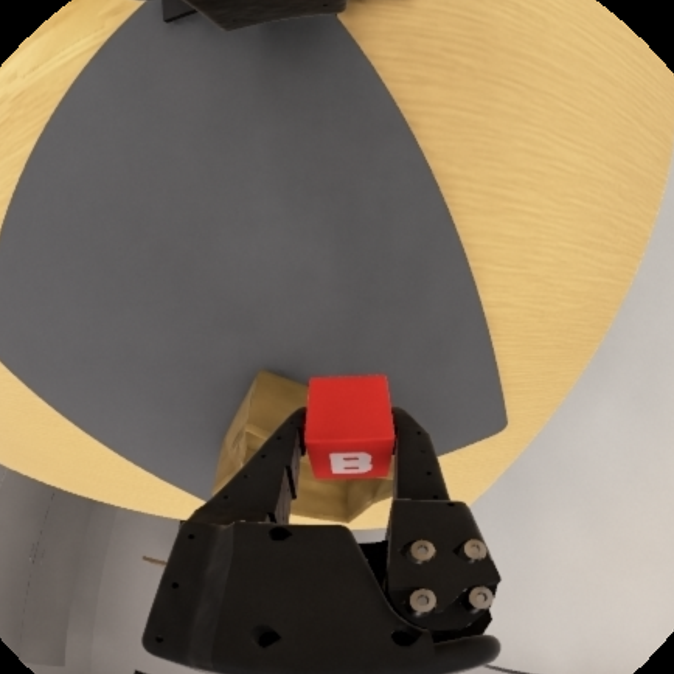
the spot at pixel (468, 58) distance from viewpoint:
3.2 inches
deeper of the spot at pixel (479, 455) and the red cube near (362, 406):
The spot at pixel (479, 455)
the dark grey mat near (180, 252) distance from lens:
5.3 inches
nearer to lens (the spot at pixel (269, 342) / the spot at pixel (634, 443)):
The spot at pixel (269, 342)
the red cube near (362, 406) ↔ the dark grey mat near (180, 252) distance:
4.5 inches
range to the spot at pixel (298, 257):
5.6 inches
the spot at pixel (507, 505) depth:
23.6 inches
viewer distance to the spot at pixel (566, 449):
16.9 inches
